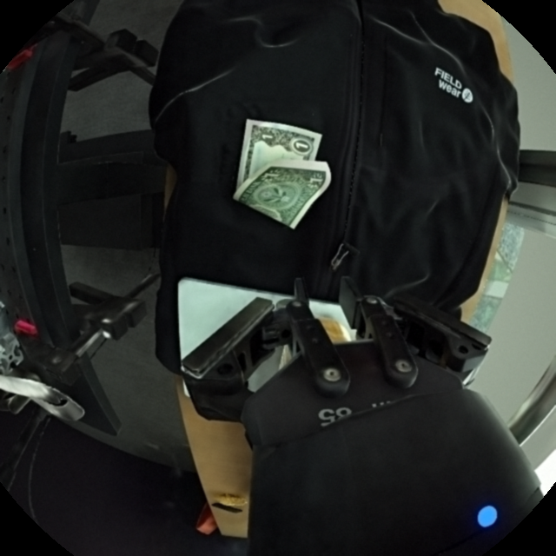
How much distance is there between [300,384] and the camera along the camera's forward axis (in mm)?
75

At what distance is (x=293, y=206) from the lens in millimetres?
200

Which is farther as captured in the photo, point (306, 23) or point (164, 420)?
point (164, 420)

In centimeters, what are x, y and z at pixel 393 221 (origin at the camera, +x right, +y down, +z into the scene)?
(11.7, -5.7, 21.6)

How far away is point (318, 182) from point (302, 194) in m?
0.016

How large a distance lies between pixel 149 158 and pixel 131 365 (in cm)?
121.6

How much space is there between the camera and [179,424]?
146.4 cm

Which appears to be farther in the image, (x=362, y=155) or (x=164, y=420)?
(x=164, y=420)

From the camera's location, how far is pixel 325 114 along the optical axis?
0.184 m

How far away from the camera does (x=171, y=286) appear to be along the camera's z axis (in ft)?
0.805

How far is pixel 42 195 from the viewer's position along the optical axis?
10.3cm

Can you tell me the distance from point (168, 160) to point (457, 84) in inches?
12.70

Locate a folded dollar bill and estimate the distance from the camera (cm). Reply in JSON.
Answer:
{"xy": [281, 193], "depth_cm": 18.7}

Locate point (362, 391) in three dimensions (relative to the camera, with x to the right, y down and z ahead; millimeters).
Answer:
(28, 38, 69)

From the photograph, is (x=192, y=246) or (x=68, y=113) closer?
(x=192, y=246)

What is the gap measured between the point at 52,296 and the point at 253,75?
25.4 centimetres

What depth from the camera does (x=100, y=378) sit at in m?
1.312

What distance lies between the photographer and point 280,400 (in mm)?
68
